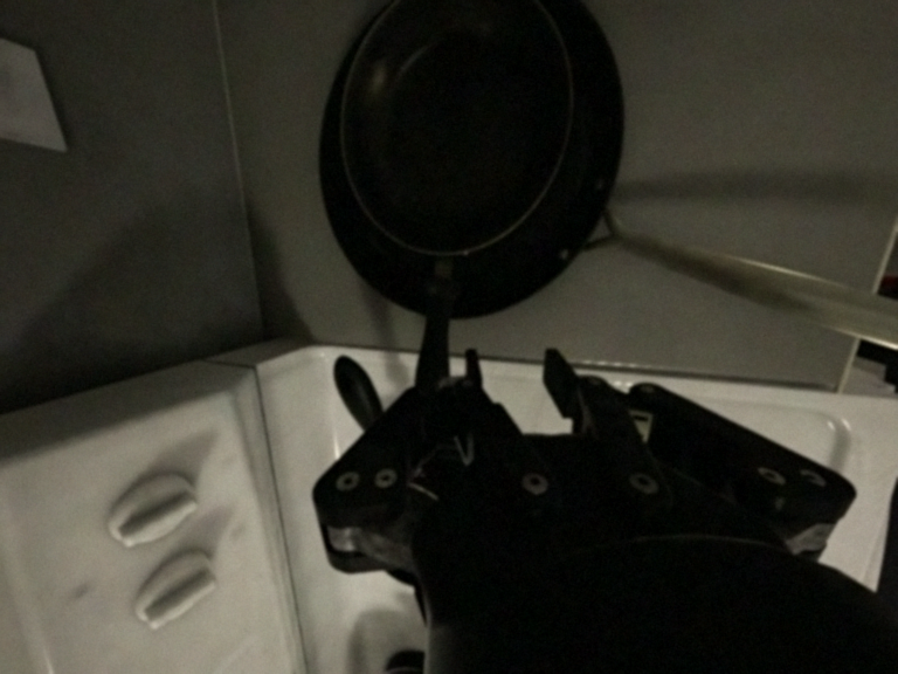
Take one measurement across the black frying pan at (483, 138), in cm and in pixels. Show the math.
Physical span ≈ 16.9 cm
Edge pixels: (355, 195), (542, 195)
Apparent span = 542 − 355 = 187 px
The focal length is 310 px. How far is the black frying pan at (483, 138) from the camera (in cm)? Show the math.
Distance from the camera = focal length × physical span / apparent span = 310 × 16.9 / 187 = 28.0 cm
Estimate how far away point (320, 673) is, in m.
0.463
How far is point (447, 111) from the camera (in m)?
0.279
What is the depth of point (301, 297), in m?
0.399
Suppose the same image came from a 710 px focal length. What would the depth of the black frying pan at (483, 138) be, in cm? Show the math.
Distance from the camera = focal length × physical span / apparent span = 710 × 16.9 / 187 = 64.2 cm
